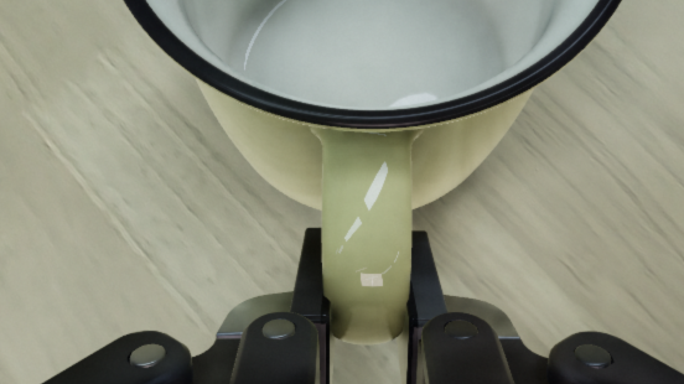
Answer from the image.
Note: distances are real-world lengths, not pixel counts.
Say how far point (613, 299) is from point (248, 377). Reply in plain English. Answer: The actual distance between point (613, 299) and point (248, 377) is close to 12.9 cm.
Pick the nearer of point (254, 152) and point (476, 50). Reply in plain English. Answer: For point (254, 152) versus point (476, 50), closer to the camera is point (254, 152).
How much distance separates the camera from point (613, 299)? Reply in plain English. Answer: In this image, the depth of point (613, 299) is roughly 17.4 cm.
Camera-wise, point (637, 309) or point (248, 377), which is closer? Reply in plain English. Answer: Between point (637, 309) and point (248, 377), the one closer to the camera is point (248, 377).
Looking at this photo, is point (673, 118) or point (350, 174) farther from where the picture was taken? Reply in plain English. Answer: From the camera's viewpoint, the farther of point (673, 118) and point (350, 174) is point (673, 118).
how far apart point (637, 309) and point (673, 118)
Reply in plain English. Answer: The distance separating point (637, 309) and point (673, 118) is roughly 6.1 cm.
